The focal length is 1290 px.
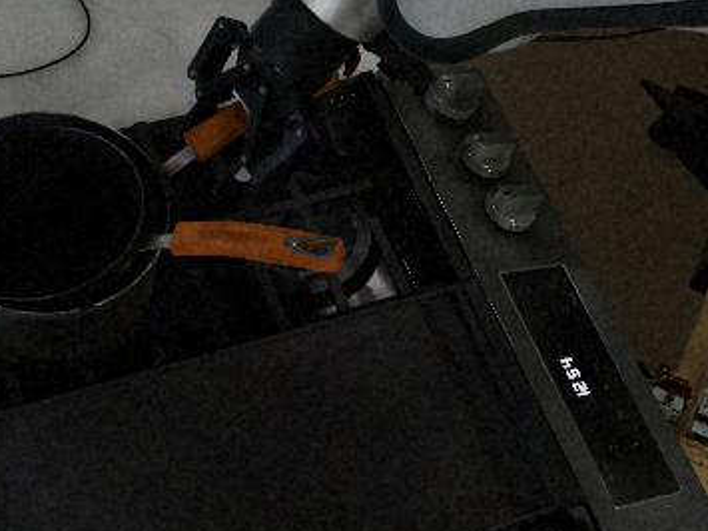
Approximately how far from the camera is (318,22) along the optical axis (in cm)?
96.8

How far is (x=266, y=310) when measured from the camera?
1212mm

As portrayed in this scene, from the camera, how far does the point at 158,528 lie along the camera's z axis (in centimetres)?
104.2

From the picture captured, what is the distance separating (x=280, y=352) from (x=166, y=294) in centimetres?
13.7

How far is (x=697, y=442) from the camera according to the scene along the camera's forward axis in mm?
1395

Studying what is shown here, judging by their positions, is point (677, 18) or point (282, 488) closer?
point (677, 18)

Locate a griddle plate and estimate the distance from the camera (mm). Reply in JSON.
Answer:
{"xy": [156, 460], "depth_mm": 1071}

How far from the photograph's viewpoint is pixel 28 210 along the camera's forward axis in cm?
113.7

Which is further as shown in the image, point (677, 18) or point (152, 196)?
point (152, 196)

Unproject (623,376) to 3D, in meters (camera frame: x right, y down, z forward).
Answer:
(0.256, 0.105, 1.226)

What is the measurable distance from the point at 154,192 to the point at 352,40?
212 mm

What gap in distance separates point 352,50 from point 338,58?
0.045 ft

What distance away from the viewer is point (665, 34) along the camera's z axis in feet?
8.831

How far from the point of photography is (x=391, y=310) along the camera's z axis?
1.178m

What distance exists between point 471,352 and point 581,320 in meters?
0.138

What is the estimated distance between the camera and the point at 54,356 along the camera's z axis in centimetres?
105.8

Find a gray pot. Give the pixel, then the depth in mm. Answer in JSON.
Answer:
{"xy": [84, 338], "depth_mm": 1042}

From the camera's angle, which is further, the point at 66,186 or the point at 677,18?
the point at 66,186

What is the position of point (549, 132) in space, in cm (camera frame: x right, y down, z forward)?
(38.2, -25.9, 251.6)
